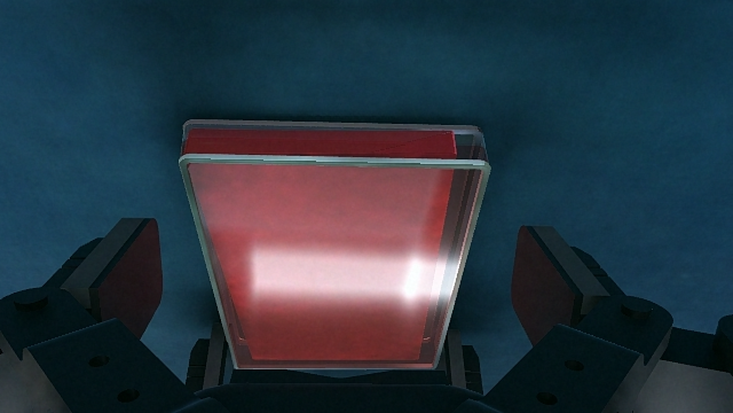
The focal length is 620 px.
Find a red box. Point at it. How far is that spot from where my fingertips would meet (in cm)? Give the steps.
Where the fingertips would meet: pixel (339, 248), depth ≈ 15.5 cm
Red box: pixel (387, 133), depth ≈ 15.3 cm
Forward = object depth − fingertip depth = 15.3 − 15.5 = -0.2 cm
Right of the fingertips ≈ 1.2 cm
Down from the fingertips ≈ -2.8 cm
Distance = √(forward² + right² + down²) = √((-0.2)² + 1.2² + (-2.8)²) = 3.1 cm
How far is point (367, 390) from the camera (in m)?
0.09
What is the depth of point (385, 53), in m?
0.14
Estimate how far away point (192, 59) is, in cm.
13.9
